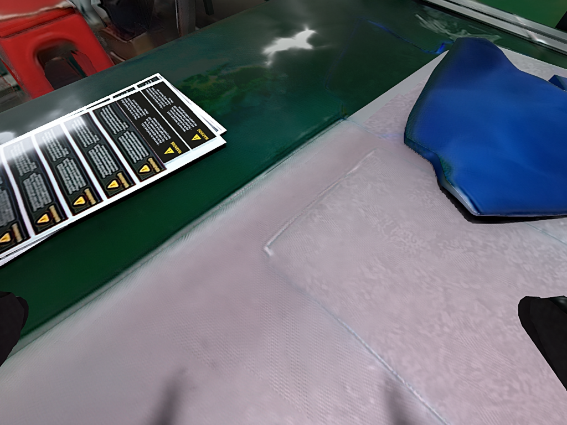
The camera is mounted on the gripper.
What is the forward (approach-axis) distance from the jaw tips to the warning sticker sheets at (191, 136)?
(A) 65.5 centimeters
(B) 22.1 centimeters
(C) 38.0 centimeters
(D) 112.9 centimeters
B
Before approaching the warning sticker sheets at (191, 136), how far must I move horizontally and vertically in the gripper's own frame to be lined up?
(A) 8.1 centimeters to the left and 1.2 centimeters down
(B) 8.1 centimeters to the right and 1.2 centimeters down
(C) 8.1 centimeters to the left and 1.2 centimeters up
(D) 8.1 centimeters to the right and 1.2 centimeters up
A
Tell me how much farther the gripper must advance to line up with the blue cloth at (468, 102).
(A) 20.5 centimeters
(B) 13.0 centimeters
A
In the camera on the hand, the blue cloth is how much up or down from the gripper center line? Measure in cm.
1.8 centimeters up.
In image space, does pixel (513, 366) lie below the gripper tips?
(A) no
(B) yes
B
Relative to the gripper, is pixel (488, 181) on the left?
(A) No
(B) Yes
A
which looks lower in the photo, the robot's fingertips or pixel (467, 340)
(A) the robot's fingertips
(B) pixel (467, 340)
B
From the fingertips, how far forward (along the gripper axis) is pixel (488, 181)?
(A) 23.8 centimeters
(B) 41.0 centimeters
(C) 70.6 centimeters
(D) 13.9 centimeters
D
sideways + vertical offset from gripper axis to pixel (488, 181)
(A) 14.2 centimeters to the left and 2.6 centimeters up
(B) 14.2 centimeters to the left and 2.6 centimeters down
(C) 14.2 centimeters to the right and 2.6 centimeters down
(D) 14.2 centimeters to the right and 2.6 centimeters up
C
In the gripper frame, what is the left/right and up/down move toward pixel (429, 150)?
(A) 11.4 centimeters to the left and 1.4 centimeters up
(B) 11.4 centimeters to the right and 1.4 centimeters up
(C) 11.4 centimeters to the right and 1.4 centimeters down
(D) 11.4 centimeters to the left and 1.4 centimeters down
C
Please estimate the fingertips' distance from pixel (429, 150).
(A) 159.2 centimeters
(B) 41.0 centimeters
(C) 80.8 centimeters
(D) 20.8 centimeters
D
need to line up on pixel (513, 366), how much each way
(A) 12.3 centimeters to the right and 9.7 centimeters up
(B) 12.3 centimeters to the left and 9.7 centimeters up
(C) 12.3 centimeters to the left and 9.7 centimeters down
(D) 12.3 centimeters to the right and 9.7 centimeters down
D
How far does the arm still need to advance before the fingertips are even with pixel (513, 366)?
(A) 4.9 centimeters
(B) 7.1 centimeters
A
